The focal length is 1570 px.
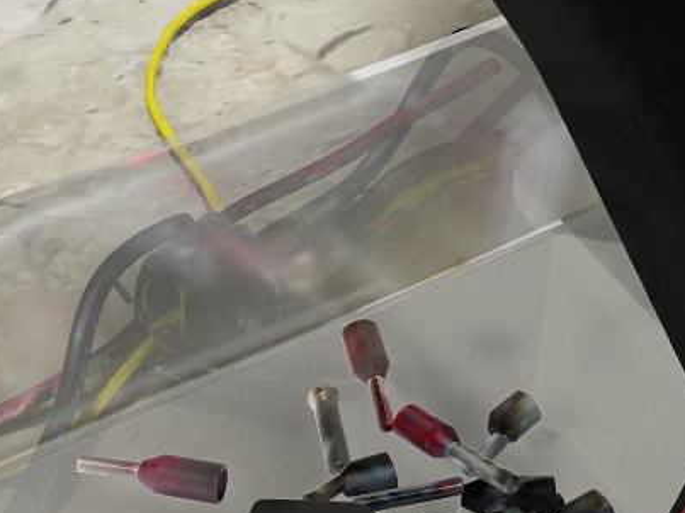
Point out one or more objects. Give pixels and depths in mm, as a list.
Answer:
- long yellow wire (175, 24): 393 mm

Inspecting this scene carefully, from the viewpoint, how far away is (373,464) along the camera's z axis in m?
0.167

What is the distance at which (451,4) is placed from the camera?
40.5 cm

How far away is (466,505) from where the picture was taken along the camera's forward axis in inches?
6.54

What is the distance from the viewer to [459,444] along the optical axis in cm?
16.8

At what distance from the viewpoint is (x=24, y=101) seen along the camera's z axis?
1.243ft

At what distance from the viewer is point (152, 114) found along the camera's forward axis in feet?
1.212

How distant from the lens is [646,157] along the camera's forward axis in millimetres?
81
